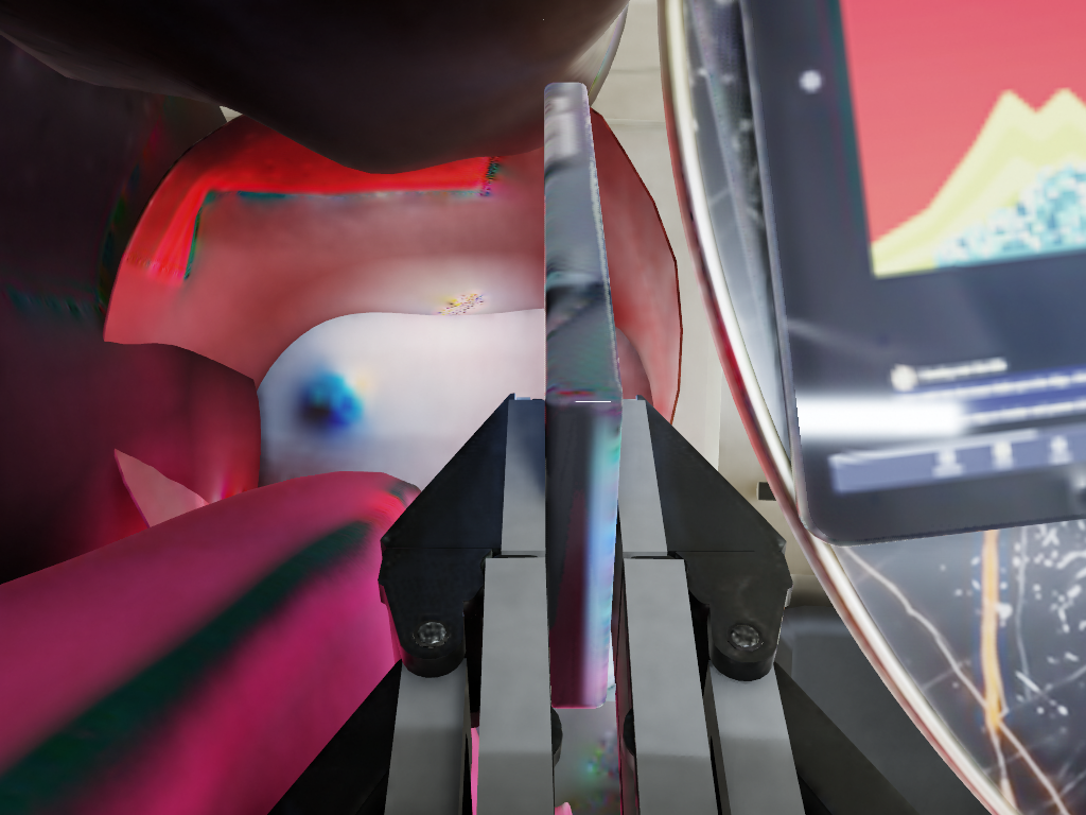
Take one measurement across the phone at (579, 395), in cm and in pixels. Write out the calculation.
Actual size ≈ 1.1 cm
Edges: (544, 395), (622, 395)
Apparent size = 622 − 544 = 78 px
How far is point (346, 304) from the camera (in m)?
0.642
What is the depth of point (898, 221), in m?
0.298
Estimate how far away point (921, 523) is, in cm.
29.9
